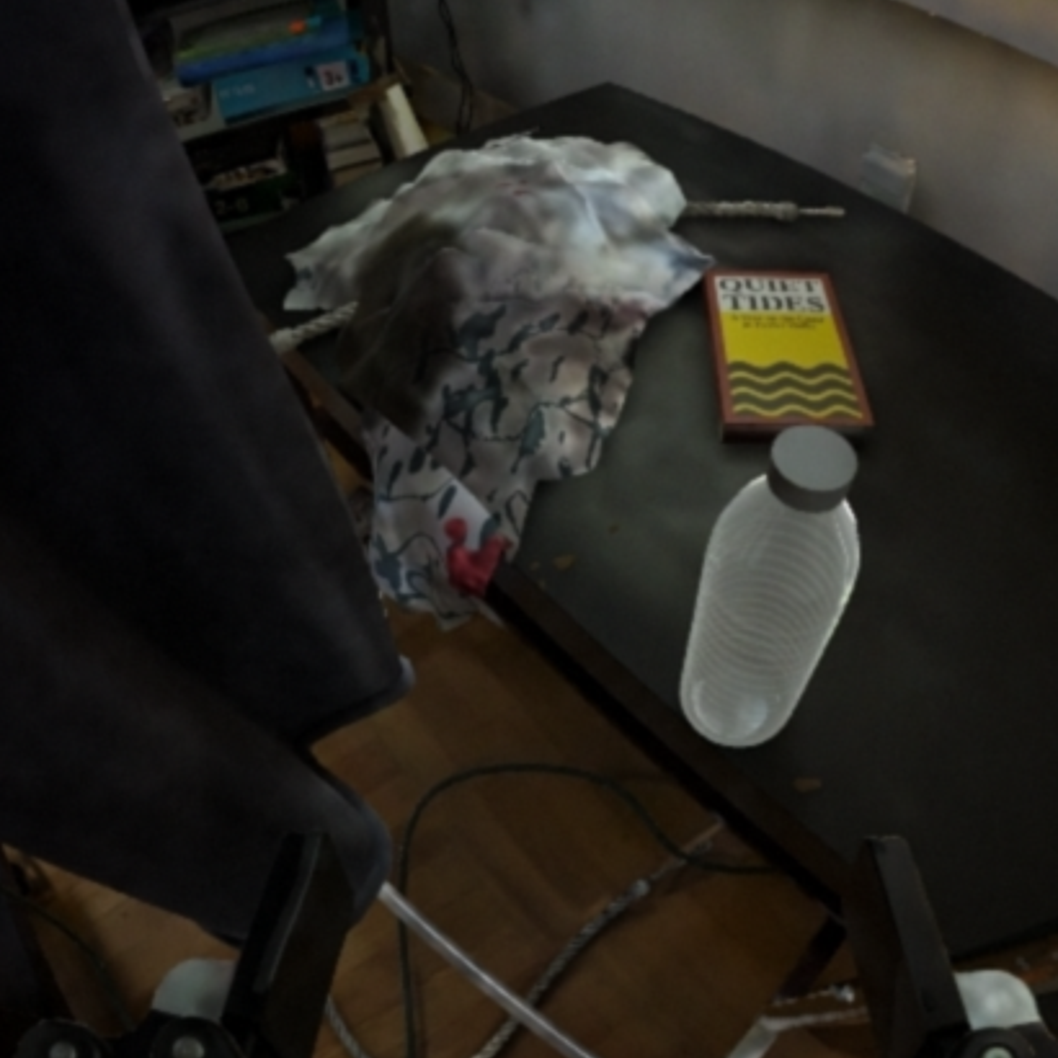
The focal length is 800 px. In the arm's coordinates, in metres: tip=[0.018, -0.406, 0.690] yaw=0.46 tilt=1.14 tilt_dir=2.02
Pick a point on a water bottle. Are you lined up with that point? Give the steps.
Water bottle: at (762, 661)
Spot straight below the gripper: (600, 999)
Offset right in the picture: about 0.066 m
Offset up in the picture: about 0.106 m
Picture right, in the arm's axes = (cos(yaw), sin(yaw)) = (cos(0.46), sin(0.46)) = (0.896, 0.444)
Picture up, in the arm's axes = (-sin(yaw), cos(yaw)) = (-0.444, 0.896)
Move = offset right * picture right + offset up * picture up = 0.066 * (0.896, 0.444) + 0.106 * (-0.444, 0.896) = (0.012, 0.124) m
New position = tip + move = (0.018, -0.406) + (0.012, 0.124) = (0.030, -0.282) m
Distance to move = sqrt(0.012^2 + 0.124^2) = 0.125 m
Lined up (within 0.02 m)? 0.125 >= 0.02, so no
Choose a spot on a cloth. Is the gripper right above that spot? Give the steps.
Cloth: at (455, 401)
Spot straight below the gripper: (600, 999)
Offset right in the picture: about -0.099 m
Offset up in the picture: about 0.337 m
Picture right, in the arm's axes = (cos(yaw), sin(yaw)) = (cos(0.46), sin(0.46)) = (0.896, 0.444)
Picture up, in the arm's axes = (-sin(yaw), cos(yaw)) = (-0.444, 0.896)
Move = offset right * picture right + offset up * picture up = -0.099 * (0.896, 0.444) + 0.337 * (-0.444, 0.896) = (-0.238, 0.258) m
New position = tip + move = (0.018, -0.406) + (-0.238, 0.258) = (-0.220, -0.148) m
Distance to move = sqrt((-0.238)^2 + 0.258^2) = 0.351 m
Lined up (within 0.02 m)? 0.351 >= 0.02, so no
